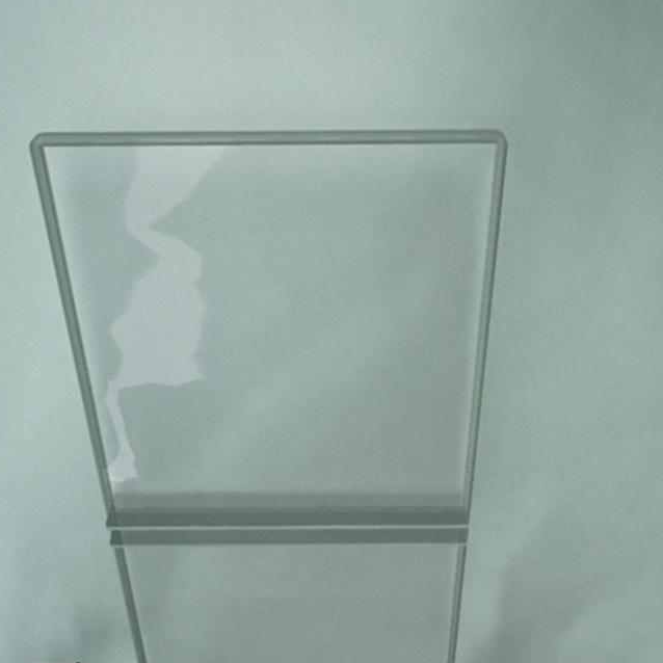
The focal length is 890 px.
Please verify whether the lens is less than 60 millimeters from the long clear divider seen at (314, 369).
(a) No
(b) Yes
a
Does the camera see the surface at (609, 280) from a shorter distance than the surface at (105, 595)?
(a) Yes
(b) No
a
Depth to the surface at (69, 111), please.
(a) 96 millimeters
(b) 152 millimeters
a
